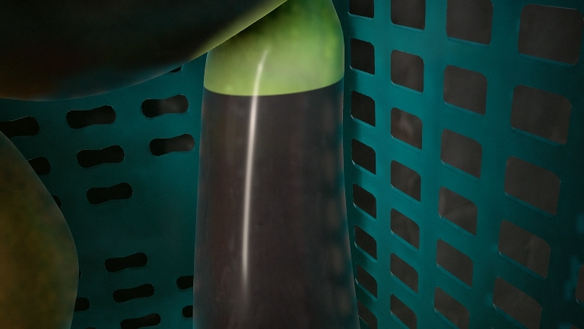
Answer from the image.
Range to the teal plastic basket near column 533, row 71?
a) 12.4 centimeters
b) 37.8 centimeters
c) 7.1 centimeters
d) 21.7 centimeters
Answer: c)
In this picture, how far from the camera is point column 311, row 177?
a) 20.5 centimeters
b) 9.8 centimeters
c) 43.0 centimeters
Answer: b)
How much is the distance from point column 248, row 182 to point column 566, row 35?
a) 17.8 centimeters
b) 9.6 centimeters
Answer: b)
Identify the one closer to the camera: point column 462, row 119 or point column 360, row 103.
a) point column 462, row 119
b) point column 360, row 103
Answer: a)
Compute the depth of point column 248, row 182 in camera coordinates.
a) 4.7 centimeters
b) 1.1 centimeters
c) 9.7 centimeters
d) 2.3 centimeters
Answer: c)
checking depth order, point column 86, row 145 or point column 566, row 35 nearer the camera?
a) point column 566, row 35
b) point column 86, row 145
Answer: b)
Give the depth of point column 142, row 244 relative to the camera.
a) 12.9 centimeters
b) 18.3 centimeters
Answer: a)
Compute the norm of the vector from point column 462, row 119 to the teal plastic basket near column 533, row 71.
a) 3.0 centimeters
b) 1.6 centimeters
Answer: b)
